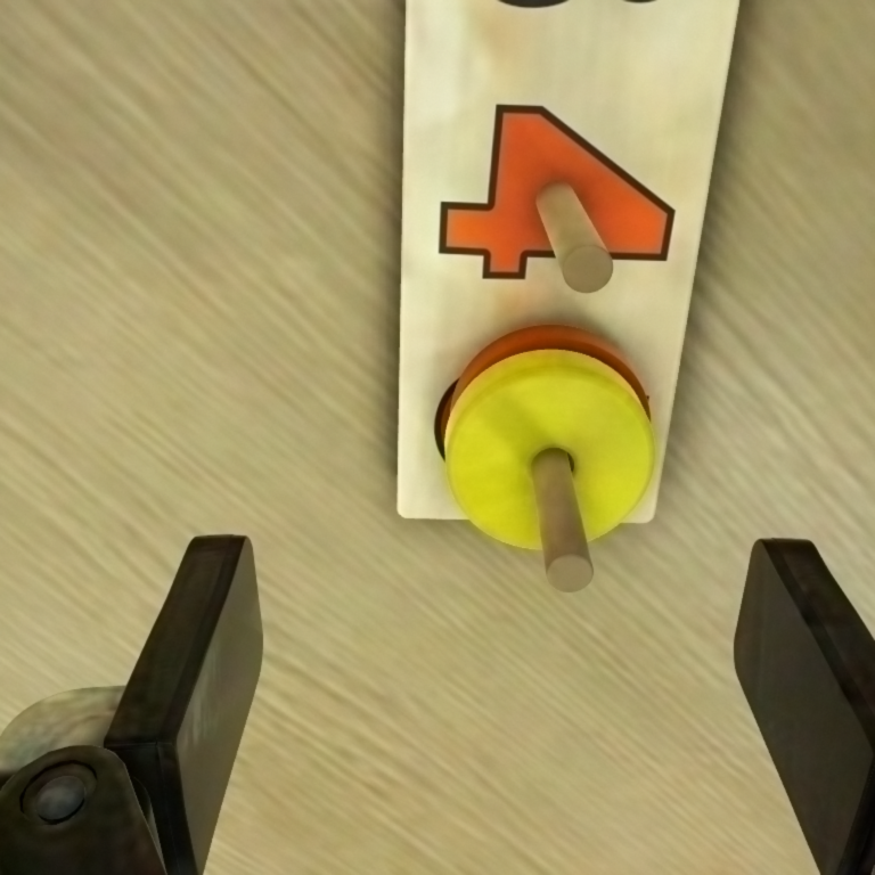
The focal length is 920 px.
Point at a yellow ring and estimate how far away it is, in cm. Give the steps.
Pixel: (567, 391)
Edges: (445, 463), (652, 432)
Size in the image = √((652 − 445)² + (463 − 432)²) = 209 px
True size ≈ 3.6 cm
Depth = focal length × true size ÷ size in the image = 920 × 3.6 ÷ 209 = 15.8 cm
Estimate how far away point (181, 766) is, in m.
0.090
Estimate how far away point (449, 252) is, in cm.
16.5
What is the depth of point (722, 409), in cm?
19.5
